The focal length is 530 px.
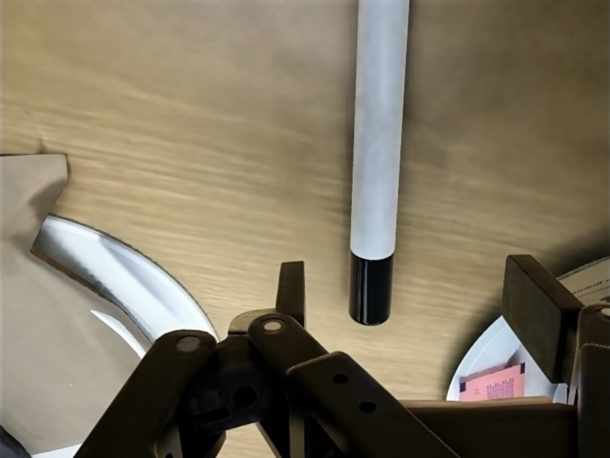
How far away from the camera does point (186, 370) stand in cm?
10.6

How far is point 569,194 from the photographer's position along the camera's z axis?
0.22 m

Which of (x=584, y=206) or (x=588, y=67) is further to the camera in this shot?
(x=584, y=206)

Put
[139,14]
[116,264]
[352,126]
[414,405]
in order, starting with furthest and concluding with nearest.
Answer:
[116,264], [352,126], [139,14], [414,405]

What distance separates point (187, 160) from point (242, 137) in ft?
0.08

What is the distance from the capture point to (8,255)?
0.21 m

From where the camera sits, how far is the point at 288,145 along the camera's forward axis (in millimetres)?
204

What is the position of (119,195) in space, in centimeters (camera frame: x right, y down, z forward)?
(-7.5, -1.4, 21.5)

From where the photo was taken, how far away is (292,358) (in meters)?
0.11

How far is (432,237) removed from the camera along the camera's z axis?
0.23m

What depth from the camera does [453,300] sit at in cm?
24.6

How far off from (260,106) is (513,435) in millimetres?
143

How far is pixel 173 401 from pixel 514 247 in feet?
0.58

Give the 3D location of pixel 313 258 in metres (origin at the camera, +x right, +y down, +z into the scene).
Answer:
(0.004, 0.013, 0.233)

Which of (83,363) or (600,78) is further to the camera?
(83,363)

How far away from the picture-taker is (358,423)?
0.08 meters

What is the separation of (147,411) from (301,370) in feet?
0.09
